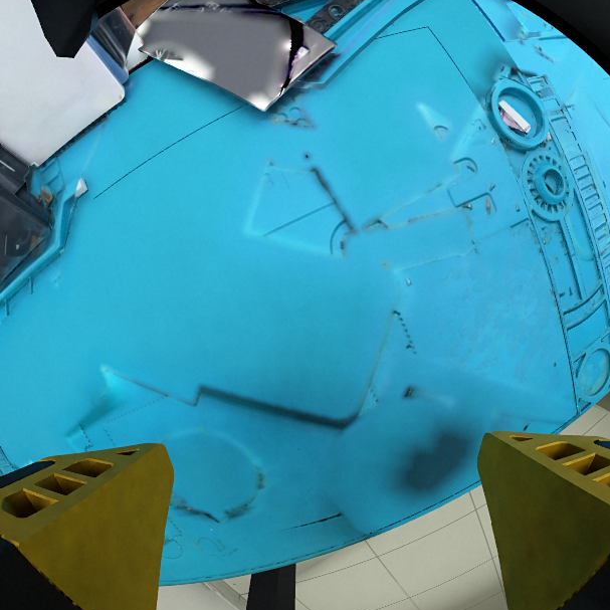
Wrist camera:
The left-right offset of the reflective screen at [252, 48] with respect to the end effector is 0.033 m left.
The gap between the jaw tips and pixel [454, 421] is about 0.105 m.
The approach-axis offset between the TCP and the reflective screen at [252, 48] is 0.084 m.
The lateral offset of pixel [513, 406] from the gripper fingertips is 0.110 m right.
Getting the TCP in line with pixel [121, 14] takes 0.099 m left and 0.175 m up.
Pixel [513, 406] sits 0.164 m from the camera.
The approach depth from the fingertips to pixel [121, 14] is about 0.068 m.
In image space, the end effector points at the reflective screen at [252, 48] after moving up.
